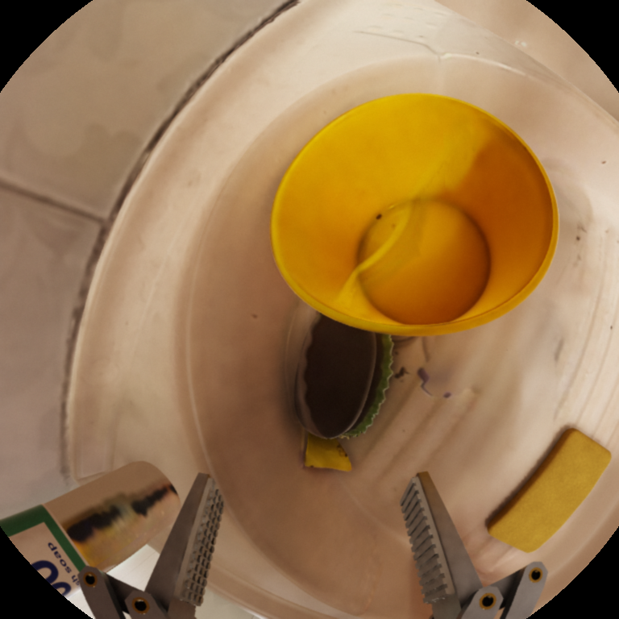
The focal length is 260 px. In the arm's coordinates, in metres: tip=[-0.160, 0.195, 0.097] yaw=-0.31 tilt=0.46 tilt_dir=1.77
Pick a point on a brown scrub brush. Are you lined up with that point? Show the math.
Brown scrub brush: at (359, 372)
Spot straight below the gripper: (340, 411)
Offset right in the image ≈ 0.014 m
Offset up in the image ≈ 0.032 m
Image right, in the arm's axes = (cos(yaw), sin(yaw)) = (cos(-0.31), sin(-0.31)) = (0.952, -0.305)
Image up, in the arm's axes = (-sin(yaw), cos(yaw)) = (0.305, 0.952)
Move = offset right · image right + offset up · image up = 0.014 · (0.952, -0.305) + 0.032 · (0.305, 0.952) = (0.023, 0.026) m
New position = tip + move = (-0.160, 0.195) + (0.023, 0.026) = (-0.137, 0.221) m
Distance to move = √(0.023² + 0.026²) = 0.035 m
Lined up (within 0.02 m)? 0.035 ≥ 0.02, so no
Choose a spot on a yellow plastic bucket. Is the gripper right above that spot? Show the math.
Yellow plastic bucket: at (404, 257)
Spot straight below the gripper: (340, 411)
Offset right in the image ≈ 0.054 m
Offset up in the image ≈ 0.127 m
Image right, in the arm's axes = (cos(yaw), sin(yaw)) = (cos(-0.31), sin(-0.31)) = (0.952, -0.305)
Image up, in the arm's axes = (-sin(yaw), cos(yaw)) = (0.305, 0.952)
Move = offset right · image right + offset up · image up = 0.054 · (0.952, -0.305) + 0.127 · (0.305, 0.952) = (0.090, 0.104) m
New position = tip + move = (-0.160, 0.195) + (0.090, 0.104) = (-0.070, 0.299) m
Distance to move = √(0.090² + 0.104²) = 0.138 m
Lined up (within 0.02 m)? 0.138 ≥ 0.02, so no
